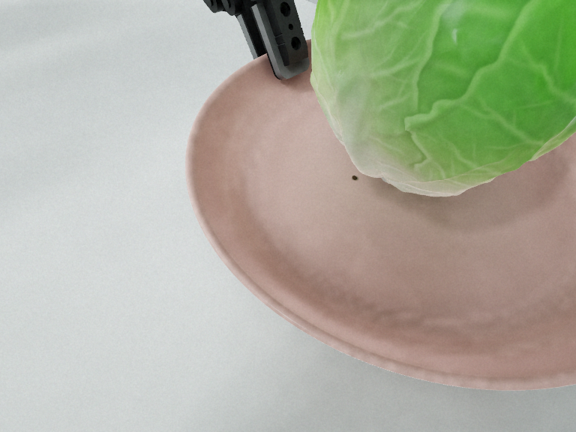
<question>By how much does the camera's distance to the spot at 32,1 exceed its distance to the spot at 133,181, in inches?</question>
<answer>8.2 inches.</answer>
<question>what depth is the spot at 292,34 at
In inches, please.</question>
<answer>6.5 inches.</answer>
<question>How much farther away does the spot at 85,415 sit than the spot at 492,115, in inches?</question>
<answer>2.9 inches.</answer>
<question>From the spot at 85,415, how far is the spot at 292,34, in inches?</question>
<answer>7.9 inches.</answer>
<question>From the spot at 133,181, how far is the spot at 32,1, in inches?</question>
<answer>15.6 inches.</answer>
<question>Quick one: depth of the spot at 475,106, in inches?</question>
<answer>2.7 inches.</answer>
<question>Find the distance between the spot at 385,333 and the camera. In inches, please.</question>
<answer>3.8 inches.</answer>
